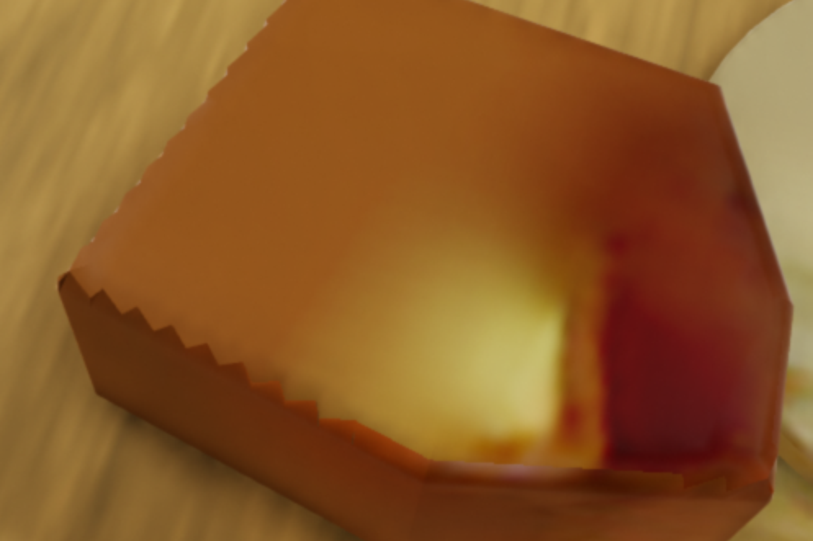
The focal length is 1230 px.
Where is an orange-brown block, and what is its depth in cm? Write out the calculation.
Location: (421, 260)
Edges: (140, 180), (783, 398)
Size in pixels = √((783 - 140)² + (398 - 180)²) = 679 px
Real size ≈ 10.0 cm
Depth = focal length · real size / size in pixels = 1230 · 10.0 / 679 = 18.1 cm
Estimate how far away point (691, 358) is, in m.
0.177
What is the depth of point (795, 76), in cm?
24.2
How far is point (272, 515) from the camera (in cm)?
21.4
